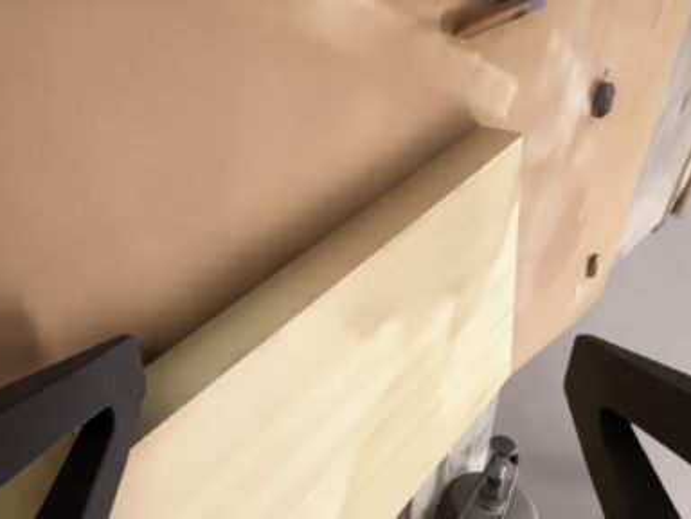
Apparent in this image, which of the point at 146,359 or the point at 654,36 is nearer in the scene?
the point at 146,359

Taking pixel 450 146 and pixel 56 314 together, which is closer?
pixel 56 314

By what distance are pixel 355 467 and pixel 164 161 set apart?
0.123 m

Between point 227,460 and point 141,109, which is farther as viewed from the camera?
point 227,460

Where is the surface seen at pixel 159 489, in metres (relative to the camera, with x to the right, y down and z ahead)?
(-0.042, 0.051, 0.116)

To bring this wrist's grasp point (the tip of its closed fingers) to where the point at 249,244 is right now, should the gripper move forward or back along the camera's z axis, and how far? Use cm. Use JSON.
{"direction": "forward", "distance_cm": 2.9}

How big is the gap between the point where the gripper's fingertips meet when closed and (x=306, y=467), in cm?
6.7

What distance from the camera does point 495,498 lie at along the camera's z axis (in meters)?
0.851

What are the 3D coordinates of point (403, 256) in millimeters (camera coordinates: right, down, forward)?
(18, -1, 159)

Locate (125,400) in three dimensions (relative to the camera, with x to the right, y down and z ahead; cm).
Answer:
(-4.2, 2.7, 9.9)

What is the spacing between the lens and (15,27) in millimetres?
85

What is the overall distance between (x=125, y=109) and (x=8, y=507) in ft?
0.262

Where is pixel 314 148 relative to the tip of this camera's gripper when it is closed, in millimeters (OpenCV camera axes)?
(-11, -51, 35)

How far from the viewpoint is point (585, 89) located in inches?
10.62

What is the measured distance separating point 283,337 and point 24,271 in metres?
0.058

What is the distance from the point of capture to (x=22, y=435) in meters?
0.069

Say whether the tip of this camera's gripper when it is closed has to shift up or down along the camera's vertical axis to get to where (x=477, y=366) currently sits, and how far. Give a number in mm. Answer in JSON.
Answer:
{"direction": "down", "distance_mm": 28}

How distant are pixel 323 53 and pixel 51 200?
0.075 m

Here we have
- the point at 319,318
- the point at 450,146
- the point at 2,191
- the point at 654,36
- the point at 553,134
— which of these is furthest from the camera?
the point at 654,36

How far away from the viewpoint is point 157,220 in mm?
114

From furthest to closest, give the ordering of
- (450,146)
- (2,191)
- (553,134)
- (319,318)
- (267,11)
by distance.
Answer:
(553,134)
(450,146)
(319,318)
(267,11)
(2,191)

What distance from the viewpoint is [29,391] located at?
72mm

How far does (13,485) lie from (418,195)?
5.07 inches

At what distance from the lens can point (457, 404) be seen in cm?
23.0

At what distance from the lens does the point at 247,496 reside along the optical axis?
0.459 feet

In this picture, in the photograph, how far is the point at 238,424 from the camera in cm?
12.8

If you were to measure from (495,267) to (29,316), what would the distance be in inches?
6.57
